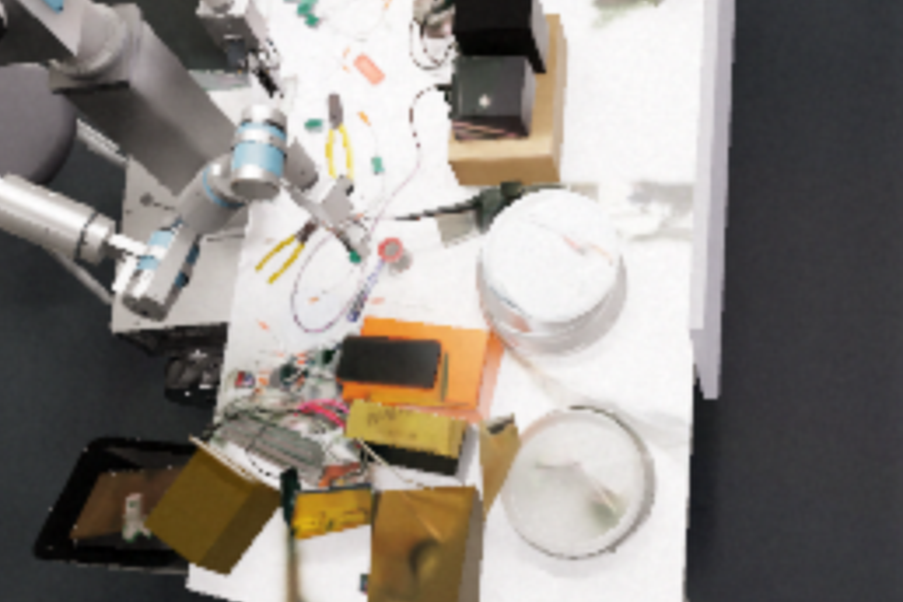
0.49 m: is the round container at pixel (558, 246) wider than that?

nope

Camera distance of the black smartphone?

1.78 m

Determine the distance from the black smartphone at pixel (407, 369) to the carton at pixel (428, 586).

0.34 m

